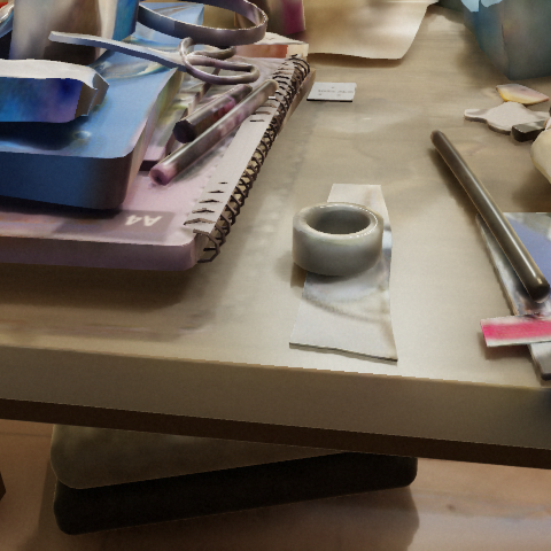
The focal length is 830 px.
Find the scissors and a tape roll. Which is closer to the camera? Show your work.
Scissors: pixel (136, 51), depth ~ 38.3 cm
Tape roll: pixel (347, 242), depth ~ 30.9 cm
Comparison: 30.9 < 38.3
Closer: tape roll
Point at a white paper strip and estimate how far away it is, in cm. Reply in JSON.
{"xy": [352, 327], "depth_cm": 28.7}
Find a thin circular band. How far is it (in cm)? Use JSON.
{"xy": [145, 18], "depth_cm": 42.6}
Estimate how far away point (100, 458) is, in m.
1.033
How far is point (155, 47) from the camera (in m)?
0.421
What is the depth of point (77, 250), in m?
0.302
